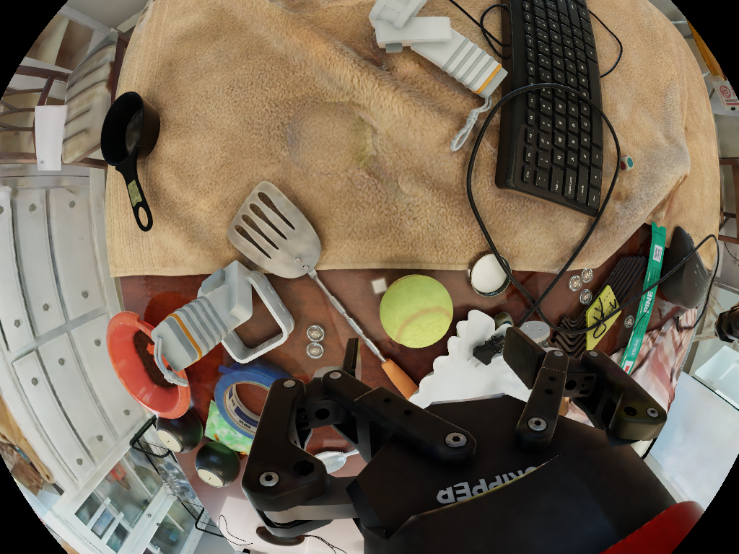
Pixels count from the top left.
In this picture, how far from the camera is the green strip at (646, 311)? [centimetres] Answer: Looks like 24.0 cm.
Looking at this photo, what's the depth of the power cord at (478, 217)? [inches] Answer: The camera is 9.4 in from the power cord at (478, 217).
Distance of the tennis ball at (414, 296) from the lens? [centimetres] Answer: Depth: 21.4 cm.
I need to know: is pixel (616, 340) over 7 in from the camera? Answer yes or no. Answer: Yes
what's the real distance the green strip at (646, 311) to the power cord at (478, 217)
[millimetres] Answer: Somewhere around 282 mm.
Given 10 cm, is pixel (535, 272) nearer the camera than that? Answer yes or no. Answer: No
